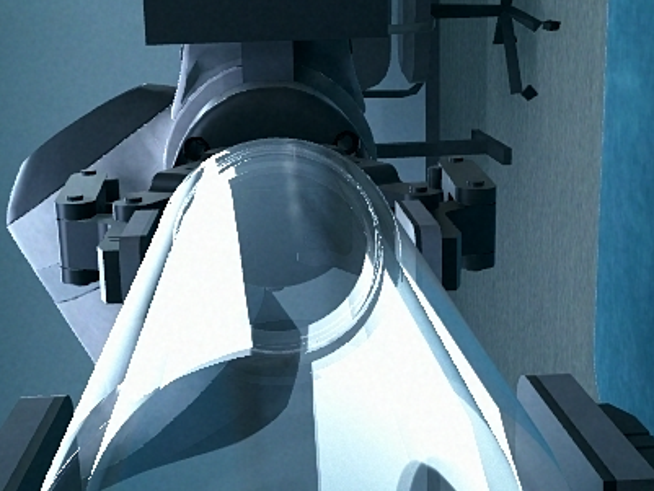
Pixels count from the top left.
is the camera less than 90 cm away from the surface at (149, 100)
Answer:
yes
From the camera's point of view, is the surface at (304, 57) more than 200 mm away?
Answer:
yes
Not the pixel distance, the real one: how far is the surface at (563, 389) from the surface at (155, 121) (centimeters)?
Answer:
approx. 35.5 cm
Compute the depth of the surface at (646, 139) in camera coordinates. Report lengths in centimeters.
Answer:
approx. 74.6 cm
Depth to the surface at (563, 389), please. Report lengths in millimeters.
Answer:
approx. 142 mm
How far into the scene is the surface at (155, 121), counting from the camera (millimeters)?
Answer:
approx. 469 mm
